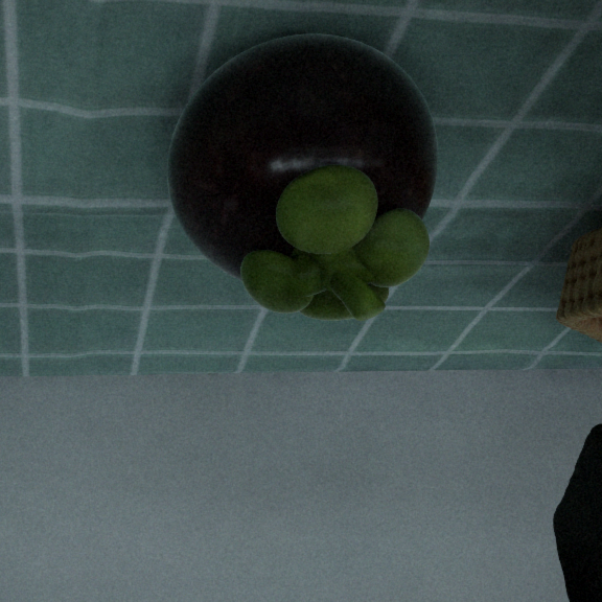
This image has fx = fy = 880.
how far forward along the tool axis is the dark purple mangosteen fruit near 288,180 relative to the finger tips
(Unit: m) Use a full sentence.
Along where the gripper points, the separation between its tips and the dark purple mangosteen fruit near 288,180 is 0.082 m.
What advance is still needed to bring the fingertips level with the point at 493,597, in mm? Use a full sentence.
Moving straight along its axis, the tool tip reaches the level of the point at 493,597 after 123 mm.
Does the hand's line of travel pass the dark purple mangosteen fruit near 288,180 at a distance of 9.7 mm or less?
nope
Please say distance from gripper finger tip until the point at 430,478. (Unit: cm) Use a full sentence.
Distance from the claw tips to the point at 430,478 is estimated at 29.5 cm.
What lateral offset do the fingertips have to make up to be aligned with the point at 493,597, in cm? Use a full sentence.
Measured left/right from the fingertips, the point at 493,597 sits 12.4 cm right.
